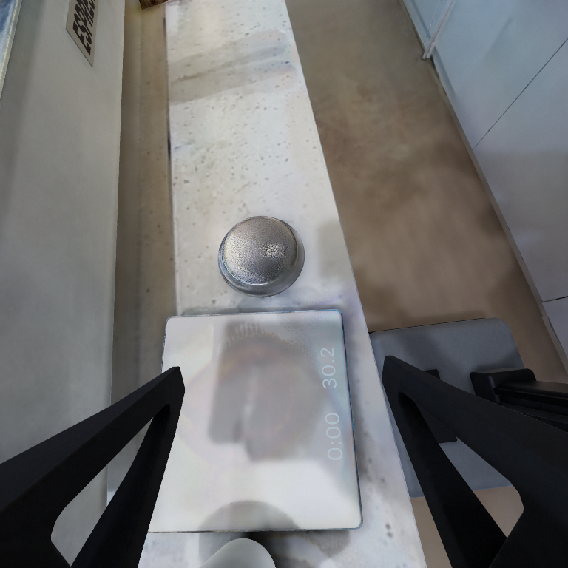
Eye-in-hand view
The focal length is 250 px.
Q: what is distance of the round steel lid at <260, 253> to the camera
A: 190 millimeters.
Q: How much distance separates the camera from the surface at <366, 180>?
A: 1226 millimeters.
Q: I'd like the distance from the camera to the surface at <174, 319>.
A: 171 millimeters.
